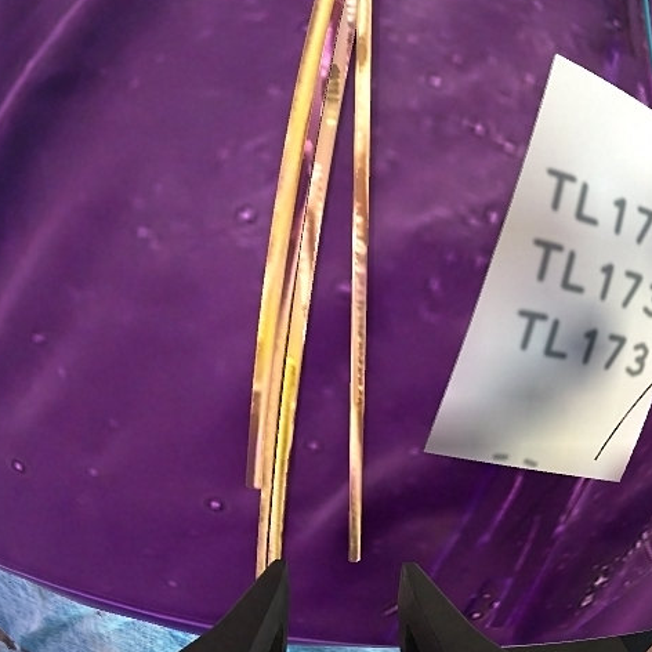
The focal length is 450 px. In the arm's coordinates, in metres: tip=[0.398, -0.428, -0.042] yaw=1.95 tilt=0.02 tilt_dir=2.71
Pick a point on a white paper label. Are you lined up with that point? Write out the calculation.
White paper label: pixel (555, 346)
Where the gripper would land: (342, 492)
Error right in the picture ≈ 0.061 m
Error up in the picture ≈ 0.050 m
Picture right, in the arm's axes = (cos(yaw), sin(yaw)) = (cos(1.95), sin(1.95)) = (-0.370, 0.929)
Picture up, in the arm's axes = (-sin(yaw), cos(yaw)) = (-0.929, -0.370)
Move = error right × picture right + error up × picture up = 0.061 × (-0.370, 0.929) + 0.050 × (-0.929, -0.370) = (-0.069, 0.038) m
New position = tip + move = (0.398, -0.428) + (-0.069, 0.038) = (0.329, -0.390) m
Distance to move = √((-0.069)² + 0.038²) = 0.079 m
Lined up (within 0.02 m)? 0.079 ≥ 0.02, so no
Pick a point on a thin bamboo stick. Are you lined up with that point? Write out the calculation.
Thin bamboo stick: pixel (268, 321)
Where the gripper would land: (342, 492)
Error right in the picture ≈ -0.020 m
Error up in the picture ≈ 0.054 m
Picture right, in the arm's axes = (cos(yaw), sin(yaw)) = (cos(1.95), sin(1.95)) = (-0.370, 0.929)
Picture up, in the arm's axes = (-sin(yaw), cos(yaw)) = (-0.929, -0.370)
Move = error right × picture right + error up × picture up = -0.020 × (-0.370, 0.929) + 0.054 × (-0.929, -0.370) = (-0.043, -0.039) m
New position = tip + move = (0.398, -0.428) + (-0.043, -0.039) = (0.355, -0.467) m
Distance to move = √((-0.043)² + (-0.039)²) = 0.058 m
Lined up (within 0.02 m)? 0.058 ≥ 0.02, so no
